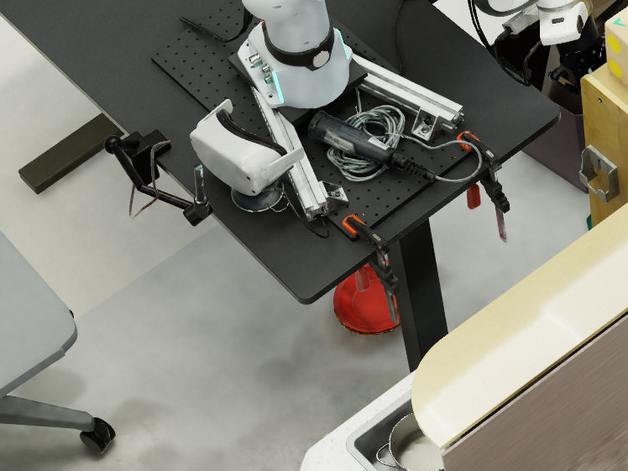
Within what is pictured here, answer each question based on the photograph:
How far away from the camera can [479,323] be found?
13.508 ft

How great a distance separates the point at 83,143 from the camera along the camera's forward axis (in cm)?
569.4

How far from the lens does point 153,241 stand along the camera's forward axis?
218.72 inches

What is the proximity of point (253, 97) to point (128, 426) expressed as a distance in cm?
83.7

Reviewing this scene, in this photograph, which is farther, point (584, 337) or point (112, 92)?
point (112, 92)

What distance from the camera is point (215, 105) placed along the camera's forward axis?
15.793 ft

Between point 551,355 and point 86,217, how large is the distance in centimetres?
178.7

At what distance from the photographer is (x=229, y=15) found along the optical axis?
194.33 inches

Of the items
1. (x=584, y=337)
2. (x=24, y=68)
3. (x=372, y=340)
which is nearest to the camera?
(x=584, y=337)

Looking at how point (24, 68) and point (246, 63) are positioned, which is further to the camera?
point (24, 68)

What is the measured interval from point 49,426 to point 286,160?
3.106 feet

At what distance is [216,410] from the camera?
528.0 cm

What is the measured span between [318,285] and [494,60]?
1.881 ft

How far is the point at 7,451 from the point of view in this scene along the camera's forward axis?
17.356 feet

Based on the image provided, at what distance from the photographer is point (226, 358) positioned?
535.1cm

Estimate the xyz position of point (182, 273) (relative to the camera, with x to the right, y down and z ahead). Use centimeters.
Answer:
(-27.5, 7.9, 549.5)

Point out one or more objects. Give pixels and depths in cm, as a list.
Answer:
- grey cable [374, 112]: 471.3 cm
- white vr headset [218, 153]: 455.9 cm

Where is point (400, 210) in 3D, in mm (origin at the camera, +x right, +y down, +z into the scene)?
(153, -44, 4626)
